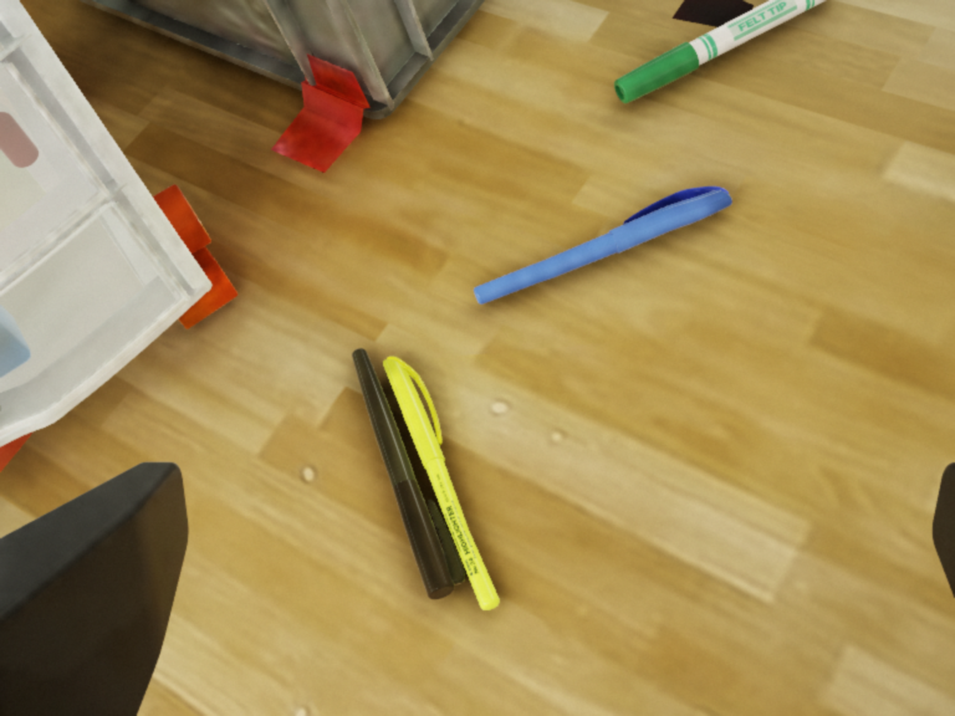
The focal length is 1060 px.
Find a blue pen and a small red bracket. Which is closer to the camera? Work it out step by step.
Blue pen: at (603, 244), depth ≈ 53.4 cm
Small red bracket: at (321, 132), depth ≈ 62.1 cm
Compare the depths: 53.4 < 62.1
Answer: blue pen
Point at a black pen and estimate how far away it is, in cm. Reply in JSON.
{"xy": [440, 584], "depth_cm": 45.6}
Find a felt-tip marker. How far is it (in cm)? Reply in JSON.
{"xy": [759, 18], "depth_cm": 58.8}
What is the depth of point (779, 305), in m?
0.51
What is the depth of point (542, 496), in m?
0.48
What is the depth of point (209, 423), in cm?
53.5
